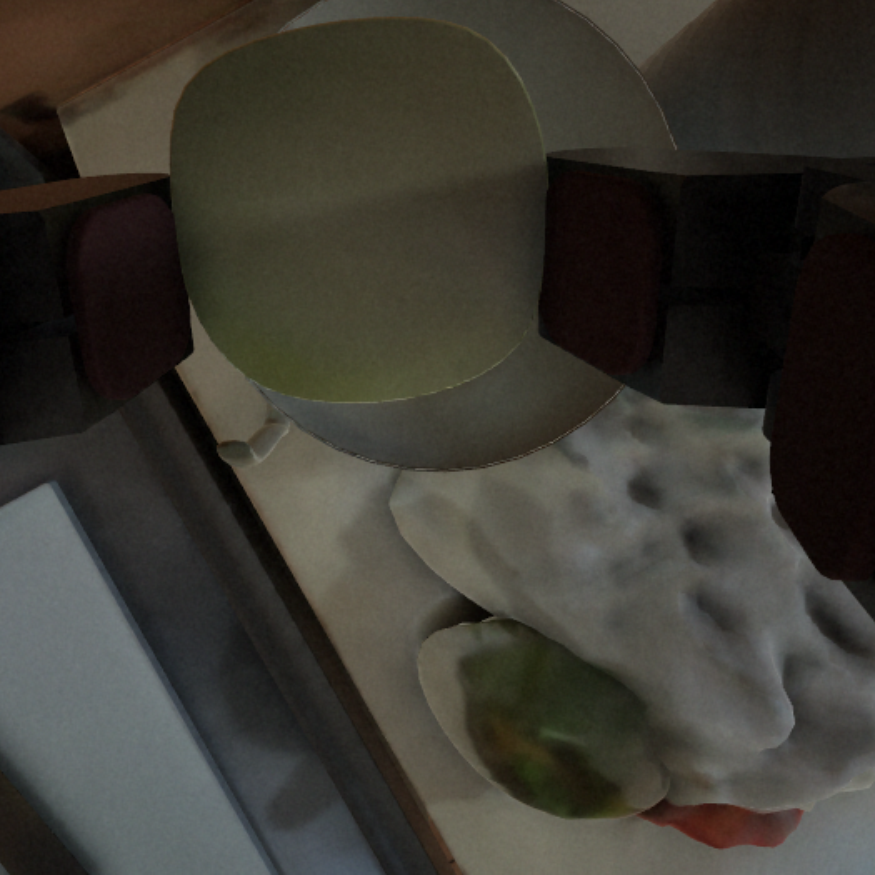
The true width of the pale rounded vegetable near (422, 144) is 64 mm.
